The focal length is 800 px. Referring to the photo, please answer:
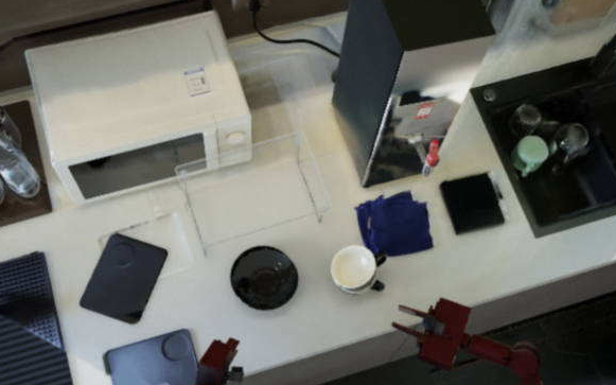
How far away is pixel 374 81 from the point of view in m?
1.653

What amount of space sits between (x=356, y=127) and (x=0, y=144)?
0.807 m

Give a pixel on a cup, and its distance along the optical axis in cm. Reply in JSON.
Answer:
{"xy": [359, 267], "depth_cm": 188.0}

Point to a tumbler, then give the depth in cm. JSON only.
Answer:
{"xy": [17, 177], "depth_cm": 178.8}

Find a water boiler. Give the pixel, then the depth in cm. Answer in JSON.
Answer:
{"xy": [379, 84], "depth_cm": 163.0}

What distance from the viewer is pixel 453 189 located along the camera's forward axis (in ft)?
6.582

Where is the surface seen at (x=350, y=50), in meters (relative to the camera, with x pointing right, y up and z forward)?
(0.094, 0.314, 1.772)

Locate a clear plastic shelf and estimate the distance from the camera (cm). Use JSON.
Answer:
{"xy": [241, 208], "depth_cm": 183.1}

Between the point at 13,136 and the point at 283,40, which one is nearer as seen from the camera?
the point at 13,136

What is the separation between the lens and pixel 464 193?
2.004 m

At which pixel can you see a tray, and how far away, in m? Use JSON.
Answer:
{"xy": [146, 379], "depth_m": 1.793}

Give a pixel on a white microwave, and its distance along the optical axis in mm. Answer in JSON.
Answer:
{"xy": [162, 118], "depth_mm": 1772}

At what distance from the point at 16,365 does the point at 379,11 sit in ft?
3.631

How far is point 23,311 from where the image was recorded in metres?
1.833

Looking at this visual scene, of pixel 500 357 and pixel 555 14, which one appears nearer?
pixel 500 357

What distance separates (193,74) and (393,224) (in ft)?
1.977

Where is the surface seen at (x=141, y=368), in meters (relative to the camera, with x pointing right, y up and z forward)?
(-0.376, -0.397, 1.802)

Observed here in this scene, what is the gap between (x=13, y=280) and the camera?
6.101 ft

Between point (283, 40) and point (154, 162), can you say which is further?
point (283, 40)

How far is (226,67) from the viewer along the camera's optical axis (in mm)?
1832

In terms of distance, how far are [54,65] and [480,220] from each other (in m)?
1.075

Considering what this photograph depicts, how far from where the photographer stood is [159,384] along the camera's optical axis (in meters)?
1.791

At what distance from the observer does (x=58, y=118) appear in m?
1.757
